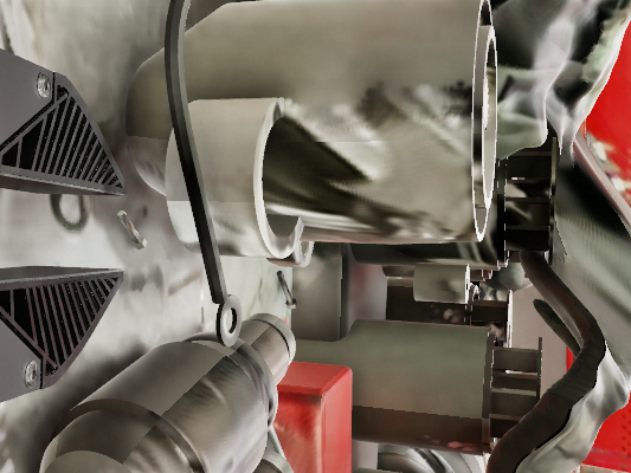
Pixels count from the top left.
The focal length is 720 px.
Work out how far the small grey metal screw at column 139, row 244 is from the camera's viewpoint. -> 26.6 centimetres
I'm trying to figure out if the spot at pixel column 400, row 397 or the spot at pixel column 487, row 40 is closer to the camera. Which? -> The spot at pixel column 487, row 40
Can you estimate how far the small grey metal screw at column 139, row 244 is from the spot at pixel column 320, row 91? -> 9.4 centimetres
